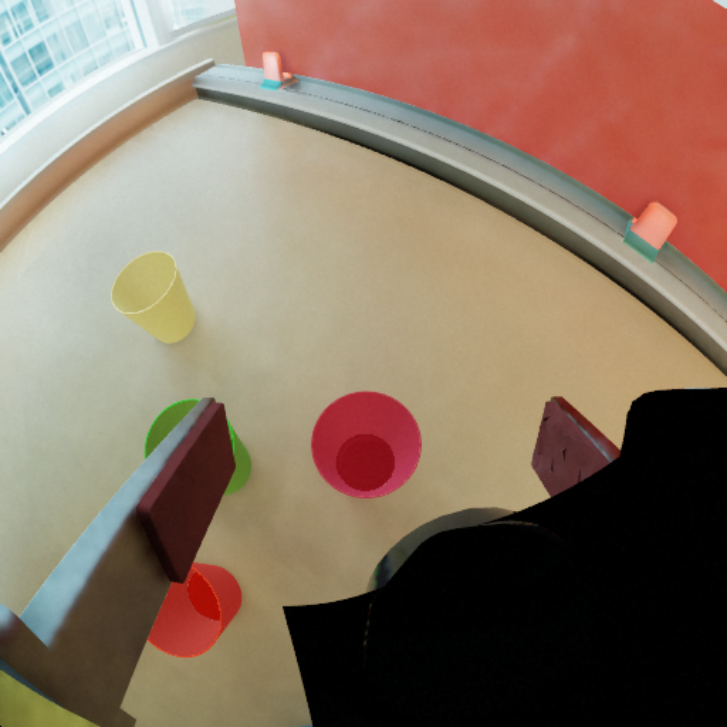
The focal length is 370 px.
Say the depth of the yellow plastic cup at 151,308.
around 302 millimetres

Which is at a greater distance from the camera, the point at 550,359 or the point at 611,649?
the point at 550,359

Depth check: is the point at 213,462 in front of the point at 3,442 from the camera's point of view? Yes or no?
yes

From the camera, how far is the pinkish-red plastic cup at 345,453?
around 328 millimetres

